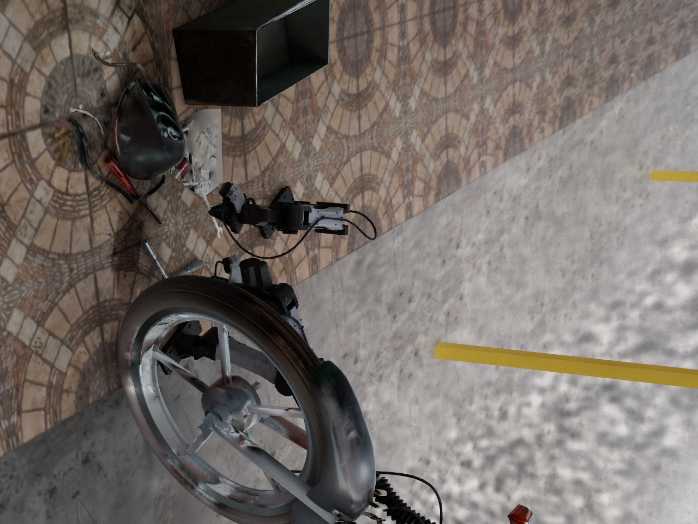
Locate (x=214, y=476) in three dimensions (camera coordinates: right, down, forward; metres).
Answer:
(-0.362, 0.575, 3.501)

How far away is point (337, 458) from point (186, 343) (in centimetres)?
80.7

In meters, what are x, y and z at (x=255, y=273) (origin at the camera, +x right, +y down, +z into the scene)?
(-0.248, 0.031, 3.470)

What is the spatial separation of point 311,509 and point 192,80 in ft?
4.088

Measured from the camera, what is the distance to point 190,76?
3.643 m

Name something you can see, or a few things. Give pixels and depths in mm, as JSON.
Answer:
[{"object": "black headlight", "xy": [148, 118], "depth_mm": 3391}, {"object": "dark metal toolbox", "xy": [210, 62], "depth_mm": 3592}, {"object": "red handled screwdriver", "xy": [122, 174], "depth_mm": 3429}]

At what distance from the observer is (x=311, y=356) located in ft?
10.125

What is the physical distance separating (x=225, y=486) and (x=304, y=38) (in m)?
1.351

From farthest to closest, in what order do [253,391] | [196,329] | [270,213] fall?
[196,329] → [270,213] → [253,391]

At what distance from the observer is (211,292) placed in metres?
3.148

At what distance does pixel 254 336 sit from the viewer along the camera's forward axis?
10.177ft

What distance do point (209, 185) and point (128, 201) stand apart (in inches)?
14.99

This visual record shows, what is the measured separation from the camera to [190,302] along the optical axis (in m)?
3.188

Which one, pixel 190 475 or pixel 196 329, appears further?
pixel 196 329

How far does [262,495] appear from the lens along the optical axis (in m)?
3.415

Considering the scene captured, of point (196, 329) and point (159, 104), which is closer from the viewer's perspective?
point (159, 104)

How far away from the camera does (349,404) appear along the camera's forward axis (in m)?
3.077

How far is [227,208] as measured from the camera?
3.631 meters
